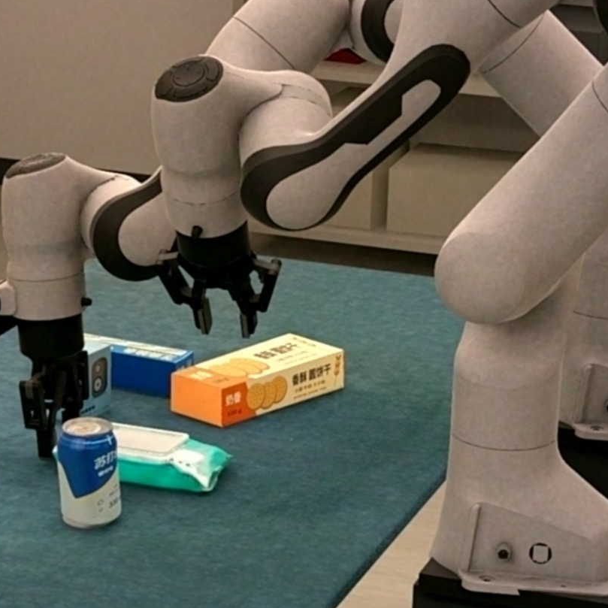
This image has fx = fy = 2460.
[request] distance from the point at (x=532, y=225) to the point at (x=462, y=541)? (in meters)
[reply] 0.3 metres
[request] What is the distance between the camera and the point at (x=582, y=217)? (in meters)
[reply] 2.4 metres
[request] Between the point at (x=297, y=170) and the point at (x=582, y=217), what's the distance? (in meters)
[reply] 0.3 metres
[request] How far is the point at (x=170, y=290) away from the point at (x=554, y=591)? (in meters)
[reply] 0.5 metres
